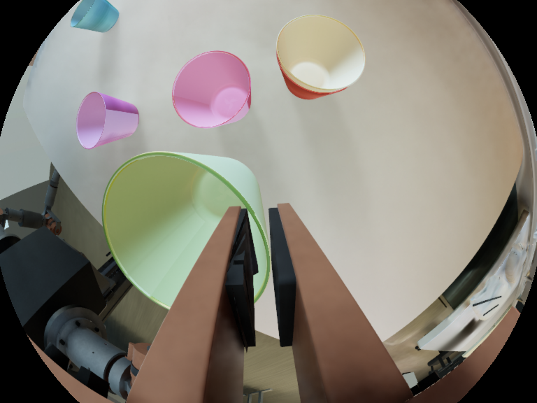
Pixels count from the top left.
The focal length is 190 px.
Q: Let me know if the purple plastic cup seen at 100,122 or the pale yellow plastic cup seen at 304,49 is nearer to the fingertips. Reply in plain English.
A: For the purple plastic cup seen at 100,122 versus the pale yellow plastic cup seen at 304,49, the item nearer the tool tip is the pale yellow plastic cup.
Q: I want to touch the pink plastic cup seen at 213,82. How should I move, in my own frame? Reply in plain English.
A: The move that takes the tool tip to the pink plastic cup seen at 213,82, in its own frame, is 5.5 centimeters left, 10.8 centimeters up and 17.1 centimeters forward.
Q: How far is the red plastic cup seen at 315,92 in front of your fingers, counting only the gripper's forward direction? Reply in plain English.
A: In the gripper's forward direction, the gap from the tips to the red plastic cup seen at 315,92 measures 10.0 centimeters.
Q: You're looking through the wrist camera. How would you move to aim straight at the red plastic cup seen at 315,92? Reply in plain English.
A: Depth aside, aligning with the red plastic cup seen at 315,92 needs a move of 4.7 centimeters right and 7.7 centimeters up.
